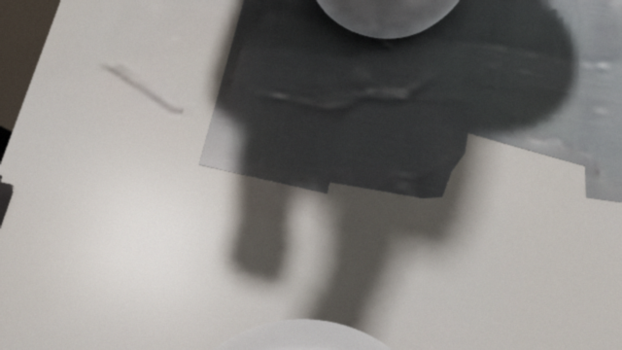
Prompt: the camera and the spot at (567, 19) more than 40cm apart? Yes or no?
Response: no

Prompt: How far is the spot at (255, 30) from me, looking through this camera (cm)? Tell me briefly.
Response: The depth is 25.9cm.

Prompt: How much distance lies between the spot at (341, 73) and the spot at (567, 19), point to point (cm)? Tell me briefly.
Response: Straight line: 9.4cm.

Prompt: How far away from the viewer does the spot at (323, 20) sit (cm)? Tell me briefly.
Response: 26.2cm, roughly.

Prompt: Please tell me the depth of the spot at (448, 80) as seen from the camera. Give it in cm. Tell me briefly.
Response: The depth is 25.4cm.

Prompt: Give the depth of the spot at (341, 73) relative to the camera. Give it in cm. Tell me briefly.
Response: The depth is 25.4cm.

